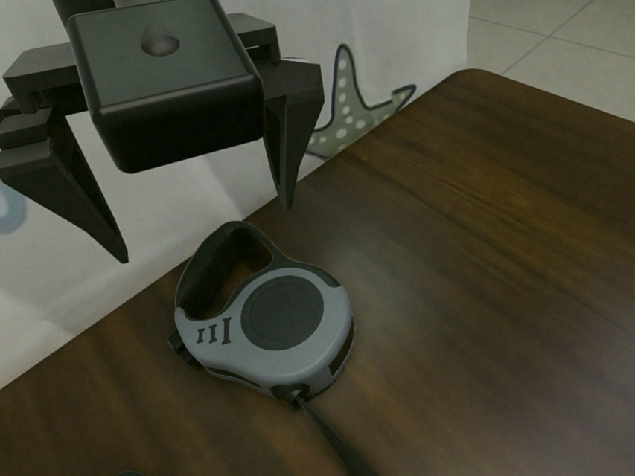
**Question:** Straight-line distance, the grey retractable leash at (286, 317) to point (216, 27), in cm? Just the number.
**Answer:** 19.6

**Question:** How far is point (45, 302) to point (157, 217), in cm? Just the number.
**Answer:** 10.7

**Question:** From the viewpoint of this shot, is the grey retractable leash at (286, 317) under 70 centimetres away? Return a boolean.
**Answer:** True

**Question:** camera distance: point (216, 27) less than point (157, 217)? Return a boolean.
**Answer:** True

